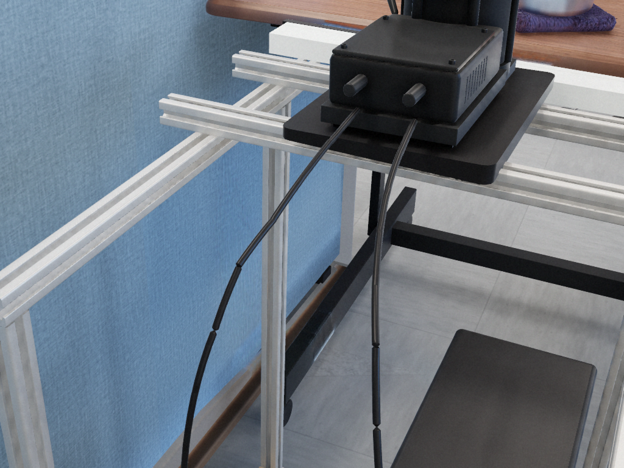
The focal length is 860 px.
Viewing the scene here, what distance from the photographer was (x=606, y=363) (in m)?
1.38

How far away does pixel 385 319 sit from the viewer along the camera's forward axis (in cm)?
146.2

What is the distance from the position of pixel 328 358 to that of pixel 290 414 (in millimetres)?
152

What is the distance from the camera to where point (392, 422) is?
1250mm

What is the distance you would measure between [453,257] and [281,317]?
2.340 ft

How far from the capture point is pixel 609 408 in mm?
760

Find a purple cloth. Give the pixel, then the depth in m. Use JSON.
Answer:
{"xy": [534, 24], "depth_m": 0.842}

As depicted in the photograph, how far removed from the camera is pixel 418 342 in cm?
141.1

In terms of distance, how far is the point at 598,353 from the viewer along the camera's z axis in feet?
4.60

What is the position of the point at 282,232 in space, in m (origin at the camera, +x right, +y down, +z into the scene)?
(-0.028, -0.001, 0.815)

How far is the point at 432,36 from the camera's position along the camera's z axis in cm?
59.5

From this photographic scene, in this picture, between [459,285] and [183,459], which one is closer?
[183,459]

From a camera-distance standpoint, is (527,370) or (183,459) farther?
(527,370)

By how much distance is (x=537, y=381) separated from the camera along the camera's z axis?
26.32 inches

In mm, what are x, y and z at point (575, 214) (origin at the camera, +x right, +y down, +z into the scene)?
(170, -13, 556)

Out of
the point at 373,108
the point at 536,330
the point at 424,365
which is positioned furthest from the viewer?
the point at 536,330

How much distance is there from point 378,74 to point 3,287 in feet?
0.87

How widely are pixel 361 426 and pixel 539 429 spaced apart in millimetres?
641
